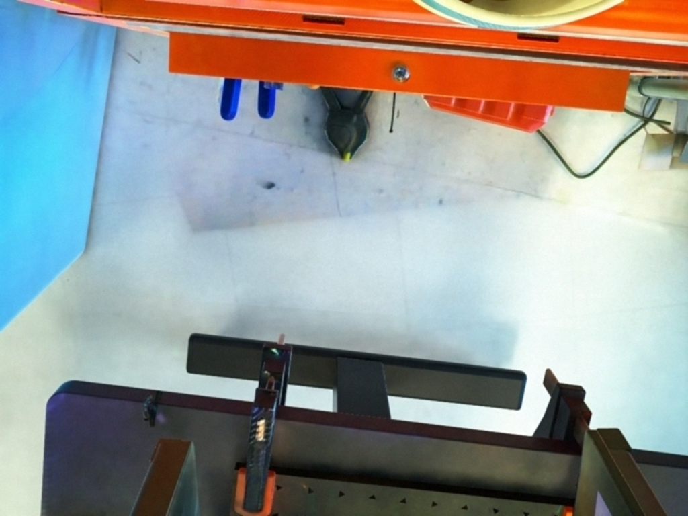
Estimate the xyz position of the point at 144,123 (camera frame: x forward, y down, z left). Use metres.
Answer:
(1.280, -0.231, 0.342)

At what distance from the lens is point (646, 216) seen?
1328 millimetres

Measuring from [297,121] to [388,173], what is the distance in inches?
7.12

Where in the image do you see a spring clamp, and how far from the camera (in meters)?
(347, 142), 1.259 meters

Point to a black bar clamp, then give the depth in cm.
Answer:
[269, 381], 61.8 cm

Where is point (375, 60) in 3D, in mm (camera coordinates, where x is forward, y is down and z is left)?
(865, -228, -37)

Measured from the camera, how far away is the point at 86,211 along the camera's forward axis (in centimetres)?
127.3

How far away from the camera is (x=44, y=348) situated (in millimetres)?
1375

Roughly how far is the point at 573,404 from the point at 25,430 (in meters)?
1.12

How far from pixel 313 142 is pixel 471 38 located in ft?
2.29

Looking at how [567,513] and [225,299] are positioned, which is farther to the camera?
[225,299]

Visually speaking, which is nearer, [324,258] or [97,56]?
[97,56]

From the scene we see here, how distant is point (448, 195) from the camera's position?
4.316ft

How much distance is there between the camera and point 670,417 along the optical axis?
1.42m

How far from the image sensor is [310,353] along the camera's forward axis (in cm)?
127.8

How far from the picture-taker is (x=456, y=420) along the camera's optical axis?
1418 millimetres

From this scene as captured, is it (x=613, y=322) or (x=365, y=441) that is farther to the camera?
(x=613, y=322)

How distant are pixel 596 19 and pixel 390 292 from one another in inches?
41.76

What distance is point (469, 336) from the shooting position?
1379 millimetres
